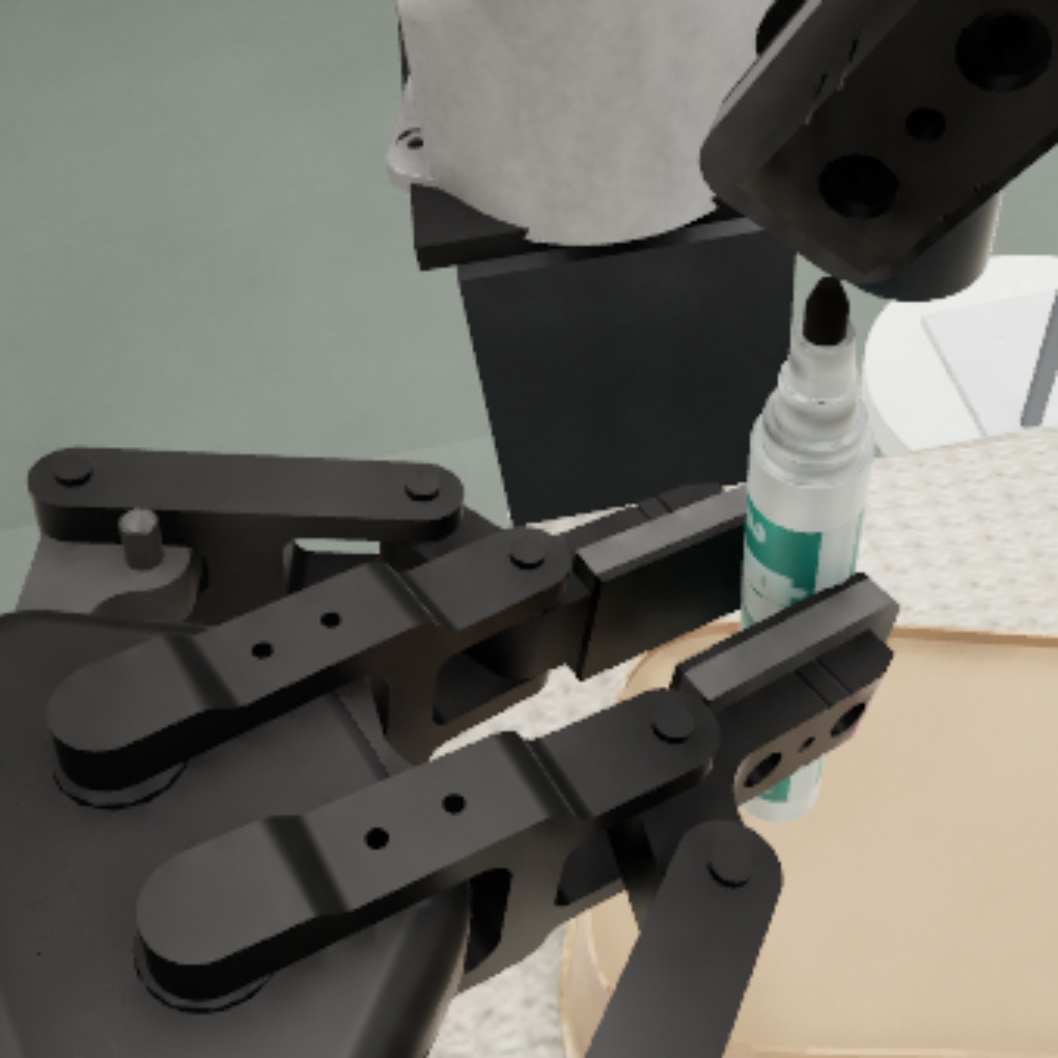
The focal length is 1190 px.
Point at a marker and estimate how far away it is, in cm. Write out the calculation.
Position in the image: (813, 455)
Edges: (749, 451), (874, 459)
Apparent size = √((874 − 749)² + (459 − 451)²) = 125 px
Real size ≈ 1.5 cm
Distance = focal length × real size ÷ apparent size = 1190 × 1.5 ÷ 125 = 14.3 cm
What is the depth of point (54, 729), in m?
0.12
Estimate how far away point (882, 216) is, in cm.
9.8
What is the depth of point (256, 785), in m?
0.13
